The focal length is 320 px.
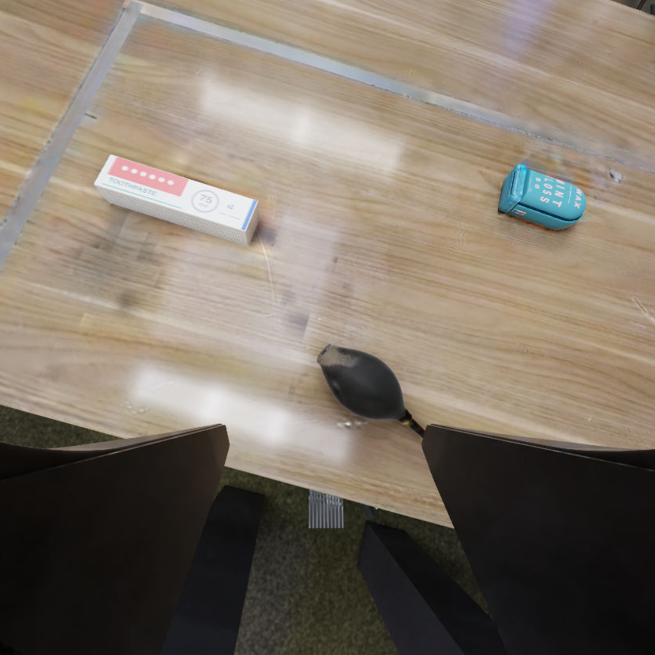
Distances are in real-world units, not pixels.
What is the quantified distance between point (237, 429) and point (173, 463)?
0.734 ft

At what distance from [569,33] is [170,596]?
0.712 metres

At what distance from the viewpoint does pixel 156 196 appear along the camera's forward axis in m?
0.295

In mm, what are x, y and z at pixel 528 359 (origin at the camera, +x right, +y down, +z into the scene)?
(208, 36, 341)

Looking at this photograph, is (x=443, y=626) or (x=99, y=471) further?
(x=443, y=626)

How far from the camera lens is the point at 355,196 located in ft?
1.182

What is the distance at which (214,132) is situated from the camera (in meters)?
0.355

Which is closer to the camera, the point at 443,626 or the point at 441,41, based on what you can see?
the point at 441,41

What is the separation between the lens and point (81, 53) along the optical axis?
1.167 feet

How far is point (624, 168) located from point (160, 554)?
1.950ft

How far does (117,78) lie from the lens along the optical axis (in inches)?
13.95

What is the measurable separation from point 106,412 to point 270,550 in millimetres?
987

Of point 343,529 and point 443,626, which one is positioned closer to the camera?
point 443,626

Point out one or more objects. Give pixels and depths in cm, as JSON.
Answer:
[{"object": "toothpaste box", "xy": [212, 207], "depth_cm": 30.0}, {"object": "black air blower", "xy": [378, 387], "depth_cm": 25.6}, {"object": "teal floss container", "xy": [546, 208], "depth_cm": 36.0}]

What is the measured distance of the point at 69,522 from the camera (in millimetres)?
41

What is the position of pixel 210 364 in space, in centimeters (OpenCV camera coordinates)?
(-11.3, 3.6, 29.2)

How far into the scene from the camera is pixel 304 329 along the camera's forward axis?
1.029ft

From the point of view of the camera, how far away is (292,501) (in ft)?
3.423
